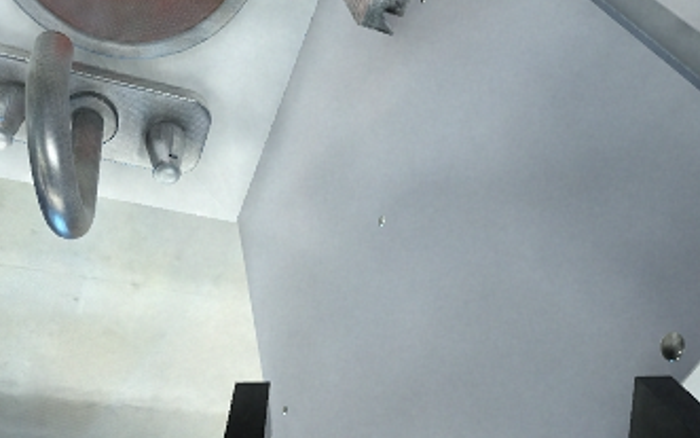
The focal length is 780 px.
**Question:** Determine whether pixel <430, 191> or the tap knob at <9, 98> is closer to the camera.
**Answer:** pixel <430, 191>

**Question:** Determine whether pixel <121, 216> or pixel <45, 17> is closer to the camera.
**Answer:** pixel <45, 17>

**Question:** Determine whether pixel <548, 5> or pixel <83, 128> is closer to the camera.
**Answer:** pixel <548, 5>

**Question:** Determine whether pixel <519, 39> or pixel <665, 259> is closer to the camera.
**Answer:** pixel <665, 259>

